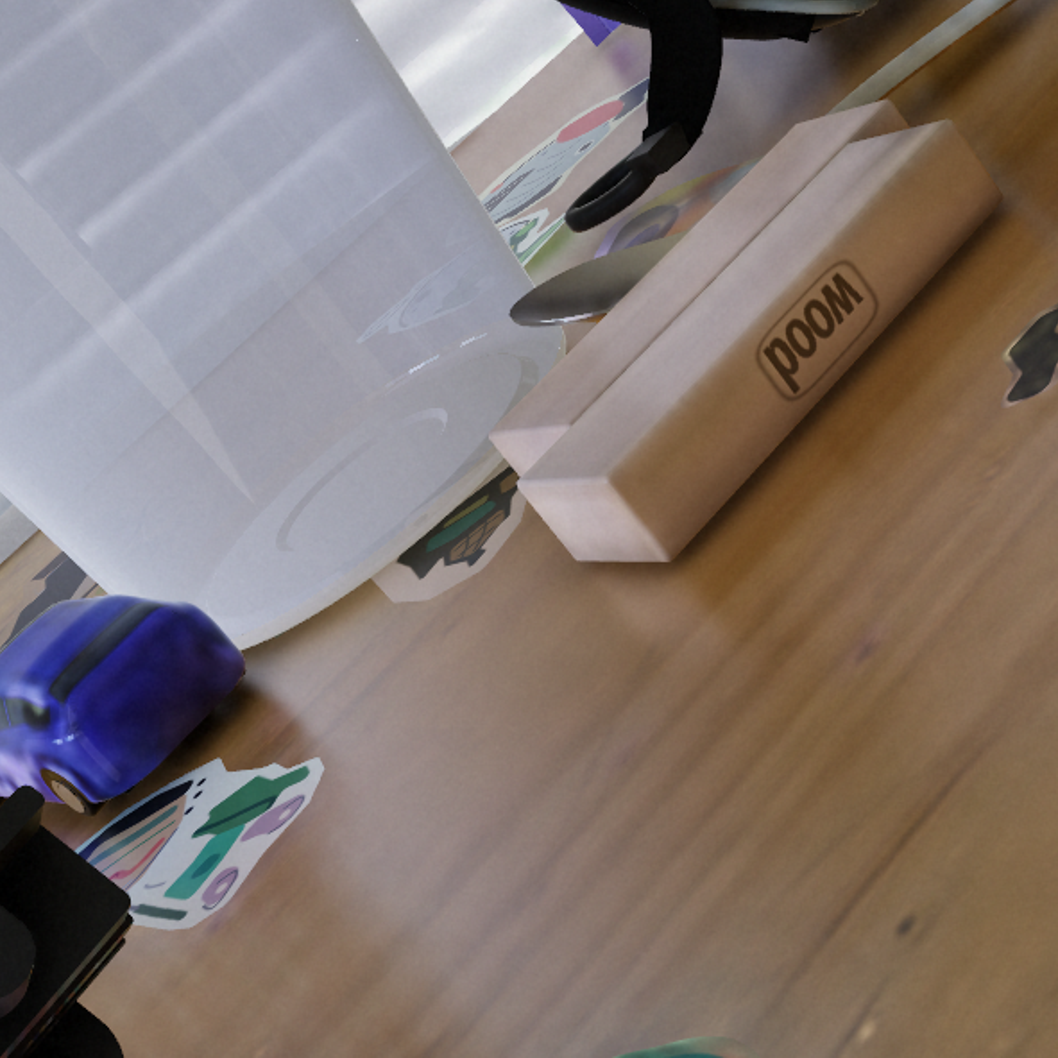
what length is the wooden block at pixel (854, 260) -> 79 mm.
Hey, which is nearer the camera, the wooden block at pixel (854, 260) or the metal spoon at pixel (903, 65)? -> The wooden block.
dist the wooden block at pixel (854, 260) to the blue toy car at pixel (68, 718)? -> 134 mm.
